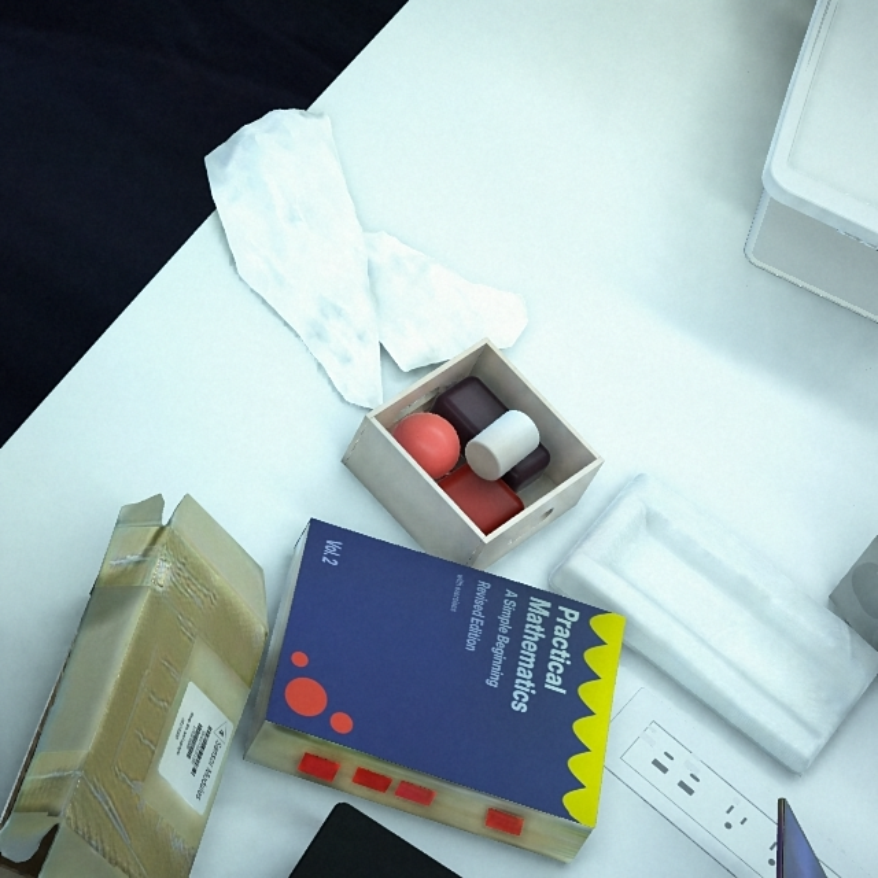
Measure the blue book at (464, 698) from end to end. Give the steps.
Actual size ≈ 24.5 cm
Endpoints: (271, 638), (606, 742)
Size in pixels = √((606 - 271)² + (742 - 638)²) = 351 px
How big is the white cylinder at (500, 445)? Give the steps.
Actual size ≈ 5.6 cm
Endpoints: (471, 469), (532, 421)
Size in pixels = √((532 - 471)² + (469 - 421)²) = 78 px
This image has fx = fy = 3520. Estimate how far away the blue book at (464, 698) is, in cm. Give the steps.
Distance = focal length × actual size / size in pixels = 3520 × 24.5 / 351 = 245.7 cm
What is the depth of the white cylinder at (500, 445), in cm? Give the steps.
Distance = focal length × actual size / size in pixels = 3520 × 5.6 / 78 = 252.7 cm
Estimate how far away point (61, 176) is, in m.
3.608
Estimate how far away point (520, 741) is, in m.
2.429
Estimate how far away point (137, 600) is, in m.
2.319
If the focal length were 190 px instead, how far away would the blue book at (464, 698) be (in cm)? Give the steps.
Distance = focal length × actual size / size in pixels = 190 × 24.5 / 351 = 13.3 cm
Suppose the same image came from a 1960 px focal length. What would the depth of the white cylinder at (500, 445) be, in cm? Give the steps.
Distance = focal length × actual size / size in pixels = 1960 × 5.6 / 78 = 140.7 cm
